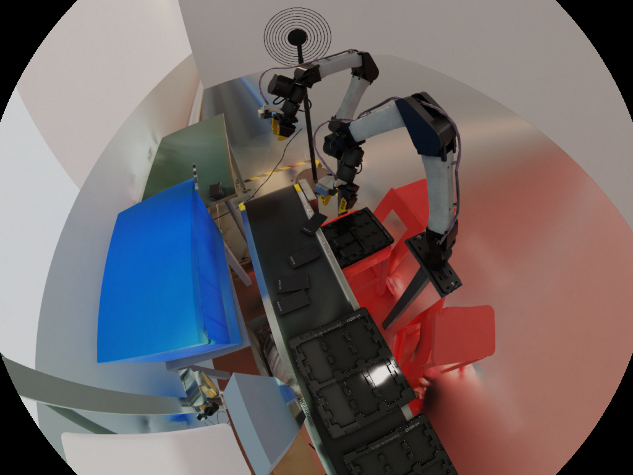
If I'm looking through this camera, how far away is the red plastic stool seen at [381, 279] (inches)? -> 46.4 inches
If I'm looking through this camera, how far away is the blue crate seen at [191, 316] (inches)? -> 17.8 inches
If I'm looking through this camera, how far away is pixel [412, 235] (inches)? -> 43.4 inches
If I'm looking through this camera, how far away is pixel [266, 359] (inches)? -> 39.9 inches
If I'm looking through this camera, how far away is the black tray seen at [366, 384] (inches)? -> 18.1 inches
